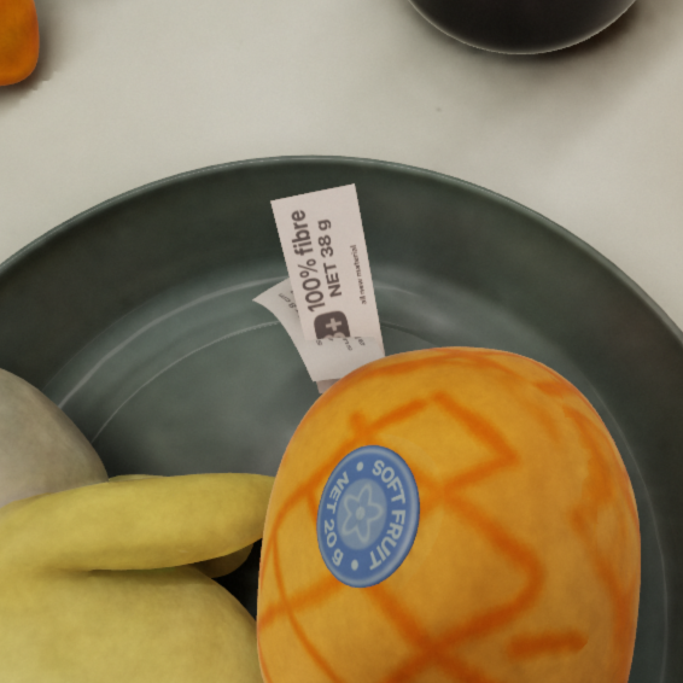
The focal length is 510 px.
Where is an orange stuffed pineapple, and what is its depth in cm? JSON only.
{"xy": [483, 474], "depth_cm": 8.2}
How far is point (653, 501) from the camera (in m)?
0.158
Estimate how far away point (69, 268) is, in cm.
15.4
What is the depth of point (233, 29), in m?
0.205
